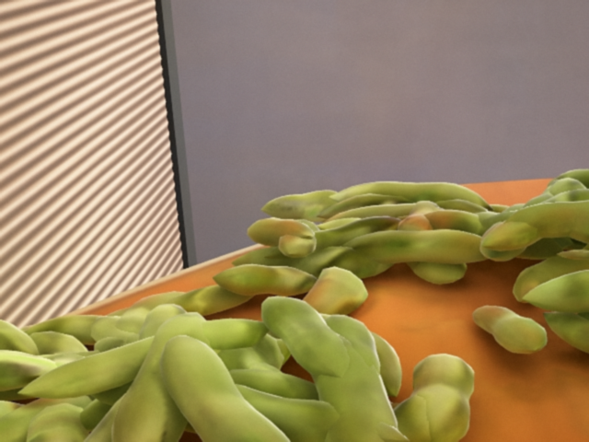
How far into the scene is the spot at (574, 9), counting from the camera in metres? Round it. approx. 2.1 m
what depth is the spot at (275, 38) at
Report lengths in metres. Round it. approx. 2.2 m
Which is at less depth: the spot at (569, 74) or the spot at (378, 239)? the spot at (378, 239)
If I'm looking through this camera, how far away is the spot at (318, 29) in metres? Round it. approx. 2.2 m
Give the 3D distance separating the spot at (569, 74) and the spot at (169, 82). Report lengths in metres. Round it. approx. 0.9 m
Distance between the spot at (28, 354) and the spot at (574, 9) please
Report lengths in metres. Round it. approx. 2.1 m
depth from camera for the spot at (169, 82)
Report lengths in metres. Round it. approx. 1.9 m
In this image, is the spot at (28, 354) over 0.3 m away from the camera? no
